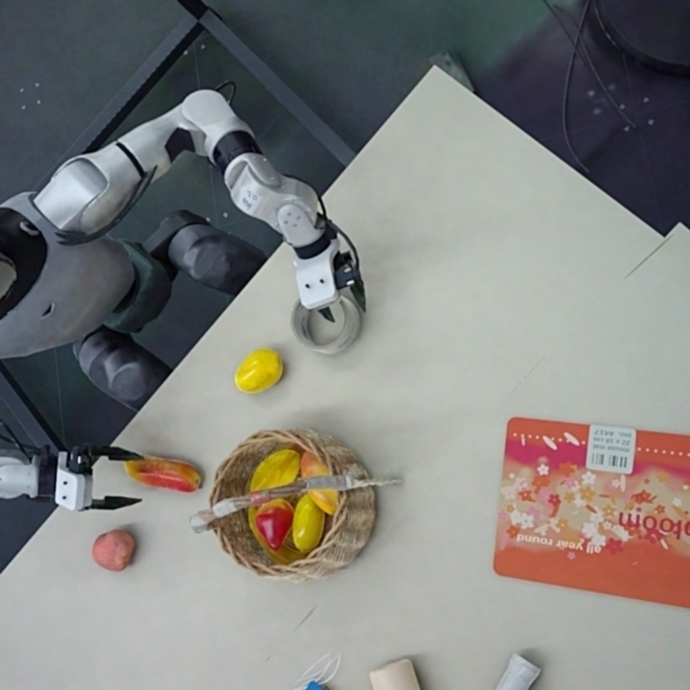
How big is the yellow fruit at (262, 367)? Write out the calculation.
Real size ≈ 7.3 cm
Endpoints: (240, 390), (277, 353)
Apparent size = √((277 - 240)² + (390 - 353)²) = 52 px
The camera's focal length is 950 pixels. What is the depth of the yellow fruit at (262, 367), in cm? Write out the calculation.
Distance = focal length × real size / apparent size = 950 × 7.3 / 52 = 133.4 cm
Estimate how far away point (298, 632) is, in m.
1.307
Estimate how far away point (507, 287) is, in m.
1.268
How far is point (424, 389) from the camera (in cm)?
128.9
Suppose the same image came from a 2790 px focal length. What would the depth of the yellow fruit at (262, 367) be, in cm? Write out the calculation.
Distance = focal length × real size / apparent size = 2790 × 7.3 / 52 = 391.7 cm
